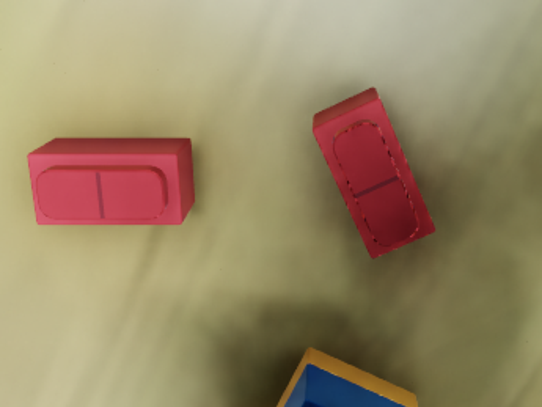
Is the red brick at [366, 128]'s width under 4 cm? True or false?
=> true
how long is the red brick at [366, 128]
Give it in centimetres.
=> approximately 3.4 cm
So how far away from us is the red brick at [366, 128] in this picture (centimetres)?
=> approximately 16.7 cm
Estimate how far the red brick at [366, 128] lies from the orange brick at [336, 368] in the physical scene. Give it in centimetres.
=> approximately 6.5 cm
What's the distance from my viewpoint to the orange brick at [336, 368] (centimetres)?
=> approximately 20.8 cm
